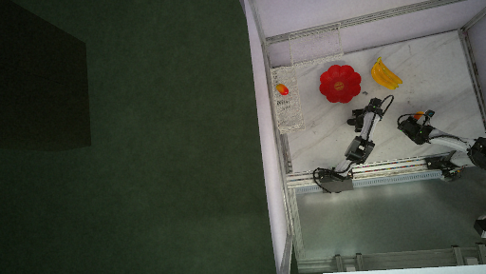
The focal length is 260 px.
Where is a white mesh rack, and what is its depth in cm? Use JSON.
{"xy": [296, 91], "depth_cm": 141.4}
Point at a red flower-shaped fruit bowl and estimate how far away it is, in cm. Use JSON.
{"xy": [344, 83], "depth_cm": 167.4}
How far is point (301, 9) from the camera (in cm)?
120.1
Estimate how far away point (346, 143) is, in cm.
163.5
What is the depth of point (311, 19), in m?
1.293
